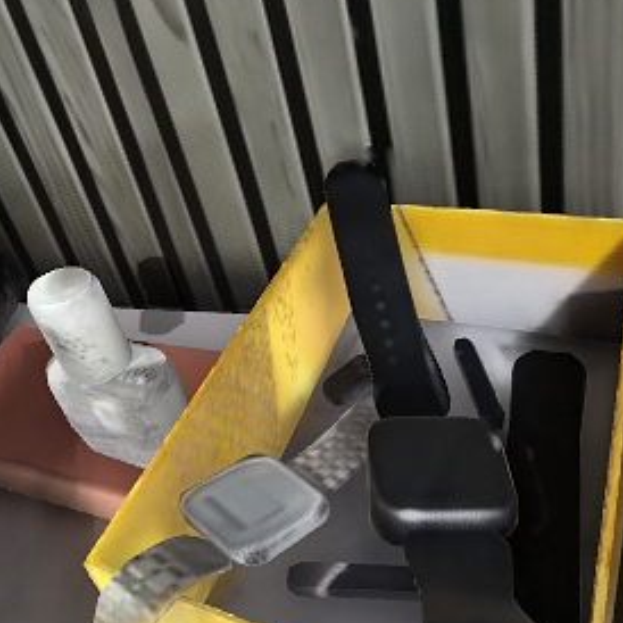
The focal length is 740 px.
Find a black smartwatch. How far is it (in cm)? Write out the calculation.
Location: (449, 551)
Edge pixels: (372, 531), (511, 478)
Span in the image = √((511 − 372)² + (531 − 478)²) = 149 px
True span ≈ 3.8 cm
Distance = focal length × true span / span in the image = 740 × 3.8 / 149 = 18.9 cm
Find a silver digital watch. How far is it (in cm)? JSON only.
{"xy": [223, 508], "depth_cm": 18.0}
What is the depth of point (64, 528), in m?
0.236
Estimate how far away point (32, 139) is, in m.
0.301
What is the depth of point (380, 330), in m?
0.235
